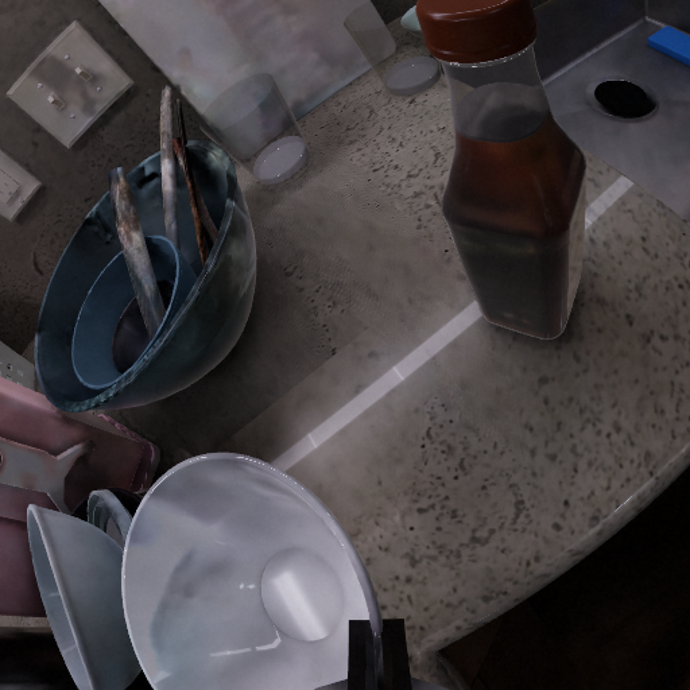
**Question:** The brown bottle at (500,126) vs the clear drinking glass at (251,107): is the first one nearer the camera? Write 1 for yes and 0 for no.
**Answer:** 1

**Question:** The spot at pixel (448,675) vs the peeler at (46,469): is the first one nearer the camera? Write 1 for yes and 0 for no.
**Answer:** 1

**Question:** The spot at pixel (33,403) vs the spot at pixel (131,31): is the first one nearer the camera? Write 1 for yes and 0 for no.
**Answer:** 1

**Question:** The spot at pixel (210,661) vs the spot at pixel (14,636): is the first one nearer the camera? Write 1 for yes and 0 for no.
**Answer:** 1

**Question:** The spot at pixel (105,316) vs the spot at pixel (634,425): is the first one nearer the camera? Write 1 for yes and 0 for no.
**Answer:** 0

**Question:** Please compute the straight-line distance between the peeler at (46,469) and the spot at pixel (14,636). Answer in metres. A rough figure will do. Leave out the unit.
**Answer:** 0.18

